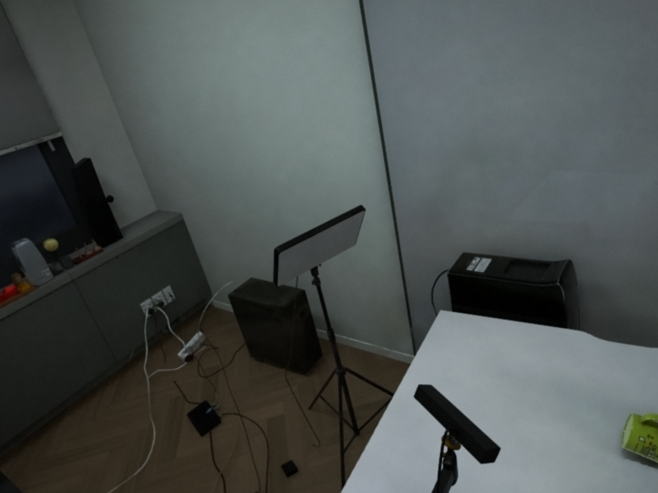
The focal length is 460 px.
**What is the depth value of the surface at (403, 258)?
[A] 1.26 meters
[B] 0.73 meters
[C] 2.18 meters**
[C]

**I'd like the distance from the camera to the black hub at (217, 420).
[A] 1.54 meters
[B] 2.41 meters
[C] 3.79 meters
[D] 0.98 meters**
[B]

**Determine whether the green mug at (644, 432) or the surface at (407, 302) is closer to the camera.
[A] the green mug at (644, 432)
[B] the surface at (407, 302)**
[A]

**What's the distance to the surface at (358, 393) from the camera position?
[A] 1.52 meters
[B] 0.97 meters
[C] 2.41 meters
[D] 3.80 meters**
[C]

